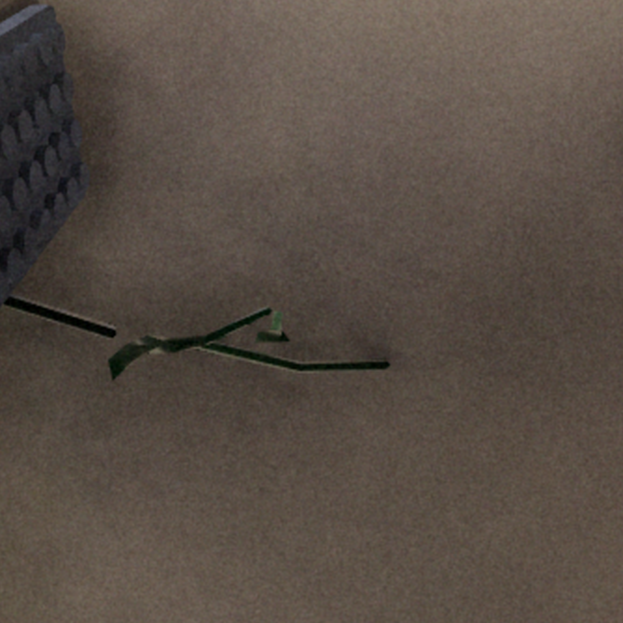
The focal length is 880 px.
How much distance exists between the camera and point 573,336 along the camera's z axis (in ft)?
0.371

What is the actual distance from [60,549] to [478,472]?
5.3cm

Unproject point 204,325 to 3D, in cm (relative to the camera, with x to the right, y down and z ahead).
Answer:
(-1.3, 0.1, 11.5)

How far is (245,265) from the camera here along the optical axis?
11.4 centimetres

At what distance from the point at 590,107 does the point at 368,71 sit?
30 millimetres

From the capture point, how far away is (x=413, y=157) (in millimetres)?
112

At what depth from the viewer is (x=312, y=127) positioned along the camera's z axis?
113mm

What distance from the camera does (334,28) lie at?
4.39 inches

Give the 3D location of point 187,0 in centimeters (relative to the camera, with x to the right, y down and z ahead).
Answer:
(-1.6, -4.0, 11.2)

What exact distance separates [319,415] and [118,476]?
2.6 centimetres

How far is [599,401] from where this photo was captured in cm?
11.4

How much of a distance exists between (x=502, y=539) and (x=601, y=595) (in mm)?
15

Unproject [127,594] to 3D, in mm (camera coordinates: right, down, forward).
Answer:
(-22, 35, 117)

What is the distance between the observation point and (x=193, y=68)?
113mm

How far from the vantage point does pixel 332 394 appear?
115 millimetres

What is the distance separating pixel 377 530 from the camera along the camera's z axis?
0.116 meters
